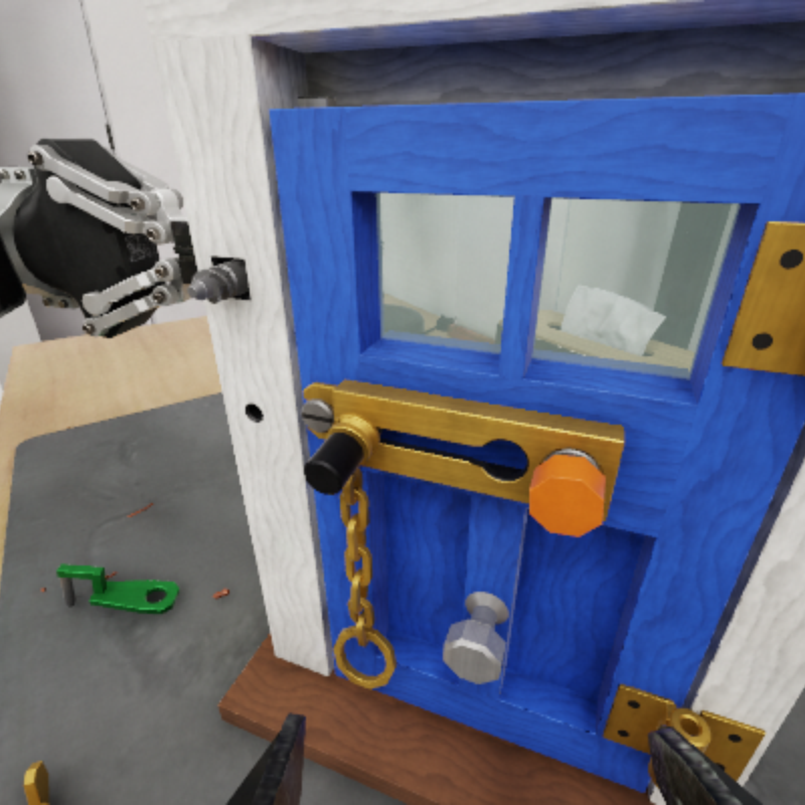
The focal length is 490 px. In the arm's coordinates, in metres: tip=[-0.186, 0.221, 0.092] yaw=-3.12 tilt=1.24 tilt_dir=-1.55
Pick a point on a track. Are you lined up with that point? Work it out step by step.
Track: at (524, 427)
Spot straight below the gripper: below the picture
Offset right in the picture ≈ 0.024 m
Offset up in the picture ≈ 0.081 m
Picture right, in the arm's axes = (cos(yaw), sin(yaw)) = (cos(-3.12), sin(-3.12)) = (-1.000, -0.022)
Picture up, in the arm's axes = (-sin(yaw), cos(yaw)) = (0.022, -1.000)
Move = offset right × picture right + offset up × picture up = 0.024 × (-1.000, -0.022) + 0.081 × (0.022, -1.000) = (-0.022, -0.082) m
New position = tip + move = (-0.186, 0.221) + (-0.022, -0.082) = (-0.208, 0.139) m
Distance to move = √((-0.022)² + (-0.082)²) = 0.085 m
Lined up (within 0.02 m)? 0.085 ≥ 0.02, so no
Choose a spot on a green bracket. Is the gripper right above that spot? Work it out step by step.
Green bracket: at (121, 592)
Spot straight below the gripper: below the picture
Offset right in the picture ≈ -0.207 m
Offset up in the picture ≈ 0.184 m
Picture right, in the arm's axes = (cos(yaw), sin(yaw)) = (cos(-3.12), sin(-3.12)) = (-1.000, -0.022)
Picture up, in the arm's axes = (-sin(yaw), cos(yaw)) = (0.022, -1.000)
Move = offset right × picture right + offset up × picture up = -0.207 × (-1.000, -0.022) + 0.184 × (0.022, -1.000) = (0.211, -0.179) m
New position = tip + move = (-0.186, 0.221) + (0.211, -0.179) = (0.025, 0.042) m
Distance to move = √(0.211² + (-0.179)²) = 0.277 m
Lined up (within 0.02 m)? 0.277 ≥ 0.02, so no
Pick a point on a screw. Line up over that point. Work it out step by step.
Screw: at (556, 490)
Spot straight below the gripper: below the picture
Offset right in the picture ≈ 0.030 m
Offset up in the picture ≈ 0.060 m
Picture right, in the arm's axes = (cos(yaw), sin(yaw)) = (cos(-3.12), sin(-3.12)) = (-1.000, -0.022)
Picture up, in the arm's axes = (-sin(yaw), cos(yaw)) = (0.022, -1.000)
Move = offset right × picture right + offset up × picture up = 0.030 × (-1.000, -0.022) + 0.060 × (0.022, -1.000) = (-0.029, -0.061) m
New position = tip + move = (-0.186, 0.221) + (-0.029, -0.061) = (-0.215, 0.160) m
Distance to move = √((-0.029)² + (-0.061)²) = 0.068 m
Lined up before moving (within 0.02 m)? 0.068 ≥ 0.02, so no
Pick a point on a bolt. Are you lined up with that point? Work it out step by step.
Bolt: at (224, 274)
Spot straight below the gripper: below the picture
Offset right in the picture ≈ -0.076 m
Offset up in the picture ≈ 0.123 m
Picture right, in the arm's axes = (cos(yaw), sin(yaw)) = (cos(-3.12), sin(-3.12)) = (-1.000, -0.022)
Picture up, in the arm's axes = (-sin(yaw), cos(yaw)) = (0.022, -1.000)
Move = offset right × picture right + offset up × picture up = -0.076 × (-1.000, -0.022) + 0.123 × (0.022, -1.000) = (0.079, -0.121) m
New position = tip + move = (-0.186, 0.221) + (0.079, -0.121) = (-0.107, 0.100) m
Distance to move = √(0.079² + (-0.121)²) = 0.145 m
Lined up (within 0.02 m)? 0.145 ≥ 0.02, so no
